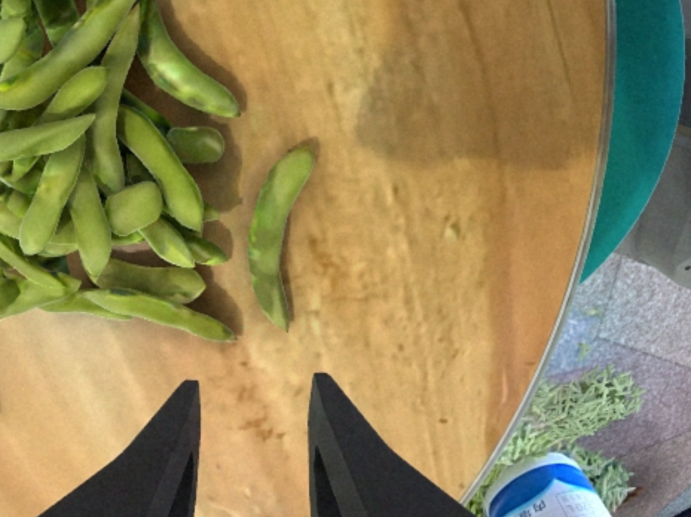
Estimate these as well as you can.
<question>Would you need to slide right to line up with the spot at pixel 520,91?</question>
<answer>Yes</answer>
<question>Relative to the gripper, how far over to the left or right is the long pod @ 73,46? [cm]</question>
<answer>For the long pod @ 73,46: 5.7cm to the left.</answer>
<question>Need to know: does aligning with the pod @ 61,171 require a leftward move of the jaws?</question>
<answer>Yes</answer>
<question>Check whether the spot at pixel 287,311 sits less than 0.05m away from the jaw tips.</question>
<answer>No</answer>
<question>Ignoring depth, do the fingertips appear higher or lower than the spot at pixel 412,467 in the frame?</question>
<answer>The fingertips are higher in the frame.</answer>
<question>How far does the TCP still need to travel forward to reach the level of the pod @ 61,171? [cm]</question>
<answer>6.7cm from the fingertips.</answer>
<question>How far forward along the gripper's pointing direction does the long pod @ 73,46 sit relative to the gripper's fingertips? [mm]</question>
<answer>80mm or so.</answer>
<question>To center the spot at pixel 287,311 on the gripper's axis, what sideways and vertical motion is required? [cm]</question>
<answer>In the tool frame, pointing the fingers straight at the spot at pixel 287,311 calls for a shift of 1.0cm to the right and 3.9cm down.</answer>
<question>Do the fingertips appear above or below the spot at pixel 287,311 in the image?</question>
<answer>In the image, the fingertips are below the spot at pixel 287,311.</answer>
